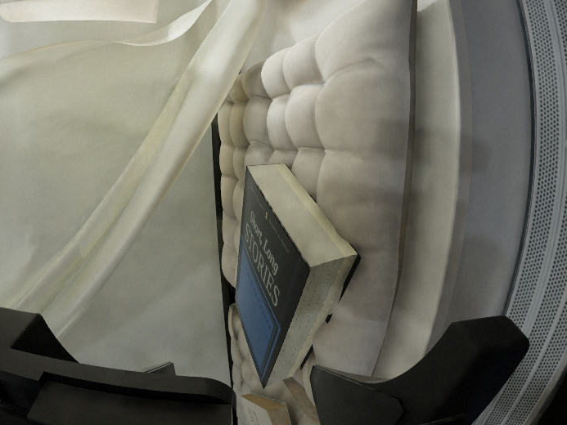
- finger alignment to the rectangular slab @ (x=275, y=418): Right by 1.5 inches, down by 9.3 inches.
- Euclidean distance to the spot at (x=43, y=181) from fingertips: 15.9 inches.
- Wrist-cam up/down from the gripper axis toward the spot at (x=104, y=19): Up.
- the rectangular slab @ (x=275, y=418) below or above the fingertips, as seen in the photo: Below.
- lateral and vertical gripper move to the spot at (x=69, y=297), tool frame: Left by 7.5 inches, down by 1.9 inches.
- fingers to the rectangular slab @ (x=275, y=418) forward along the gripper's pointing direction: 4.3 inches.
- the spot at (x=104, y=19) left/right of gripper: Left.
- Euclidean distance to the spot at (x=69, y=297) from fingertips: 9.2 inches.
